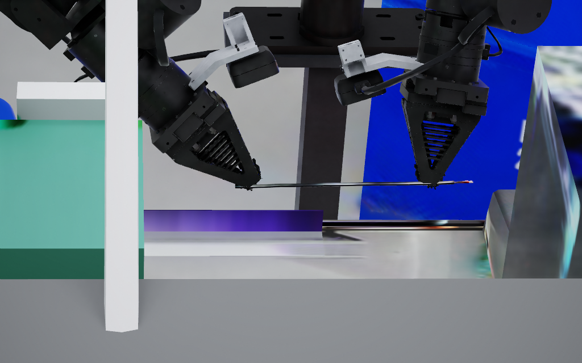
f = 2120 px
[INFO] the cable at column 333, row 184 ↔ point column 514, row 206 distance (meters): 0.4
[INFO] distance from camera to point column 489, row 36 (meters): 2.8
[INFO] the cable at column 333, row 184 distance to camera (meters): 1.9
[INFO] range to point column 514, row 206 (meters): 1.5
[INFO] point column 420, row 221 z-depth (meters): 1.9
